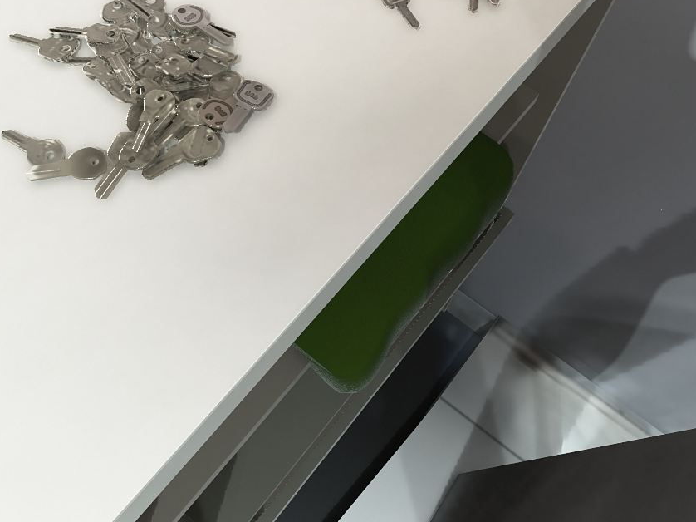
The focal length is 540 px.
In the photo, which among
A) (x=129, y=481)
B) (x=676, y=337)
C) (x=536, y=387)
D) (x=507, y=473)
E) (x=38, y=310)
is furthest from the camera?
(x=536, y=387)

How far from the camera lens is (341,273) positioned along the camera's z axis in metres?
0.312

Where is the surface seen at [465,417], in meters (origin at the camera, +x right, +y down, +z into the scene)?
(0.246, 0.328, 1.103)

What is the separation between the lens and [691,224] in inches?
26.60

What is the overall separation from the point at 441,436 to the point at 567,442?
0.862ft

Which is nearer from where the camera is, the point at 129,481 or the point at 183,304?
the point at 129,481

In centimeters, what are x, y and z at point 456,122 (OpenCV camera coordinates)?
(7.0, -8.8, 34.6)

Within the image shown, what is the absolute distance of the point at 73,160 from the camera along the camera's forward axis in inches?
12.87

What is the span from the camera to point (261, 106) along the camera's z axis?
1.121 feet

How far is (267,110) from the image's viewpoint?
1.143 ft

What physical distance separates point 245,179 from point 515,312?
92.8 cm

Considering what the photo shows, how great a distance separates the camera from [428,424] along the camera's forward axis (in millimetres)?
1097

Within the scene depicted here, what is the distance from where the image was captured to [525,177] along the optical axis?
2.692 ft

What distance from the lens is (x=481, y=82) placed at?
0.359 metres

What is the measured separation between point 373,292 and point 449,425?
698 millimetres

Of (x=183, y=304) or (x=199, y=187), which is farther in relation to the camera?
(x=199, y=187)

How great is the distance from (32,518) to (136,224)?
0.515 feet
